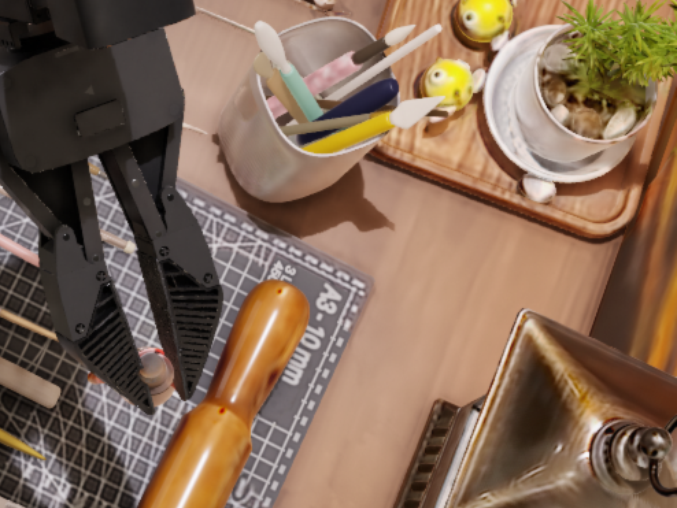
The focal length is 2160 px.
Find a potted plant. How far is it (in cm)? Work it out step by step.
Pixel: (570, 71)
Edge pixels: (542, 42), (656, 105)
Span in pixels = sqrt((656 - 542)^2 + (105 - 42)^2) = 130 px
Physical span: about 7.3 cm
Distance from the camera = focal length * physical span / span in pixels = 2160 * 7.3 / 130 = 121.3 cm
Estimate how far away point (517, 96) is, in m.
1.225
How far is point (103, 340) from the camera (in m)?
0.944
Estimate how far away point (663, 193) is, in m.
1.232
